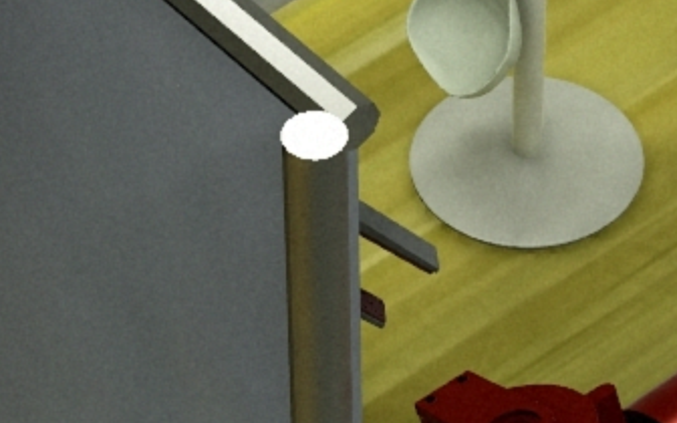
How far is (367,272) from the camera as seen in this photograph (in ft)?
9.110

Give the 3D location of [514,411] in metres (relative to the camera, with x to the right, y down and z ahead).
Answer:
(0.078, 0.089, 2.063)

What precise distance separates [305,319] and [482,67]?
3.395 feet

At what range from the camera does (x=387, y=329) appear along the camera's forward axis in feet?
9.011

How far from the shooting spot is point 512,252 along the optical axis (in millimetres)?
2786

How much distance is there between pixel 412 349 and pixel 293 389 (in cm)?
98.3

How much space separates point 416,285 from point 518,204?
0.276ft

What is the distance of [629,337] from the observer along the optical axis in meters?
2.740

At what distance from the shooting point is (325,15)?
2.923m

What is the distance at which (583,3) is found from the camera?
2927mm

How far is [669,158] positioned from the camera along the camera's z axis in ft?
9.305

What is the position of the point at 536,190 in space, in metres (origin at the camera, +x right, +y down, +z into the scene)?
(0.120, -0.013, 2.805)

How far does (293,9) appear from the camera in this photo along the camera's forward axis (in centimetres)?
292.7

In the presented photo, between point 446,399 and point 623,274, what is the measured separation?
0.701 meters
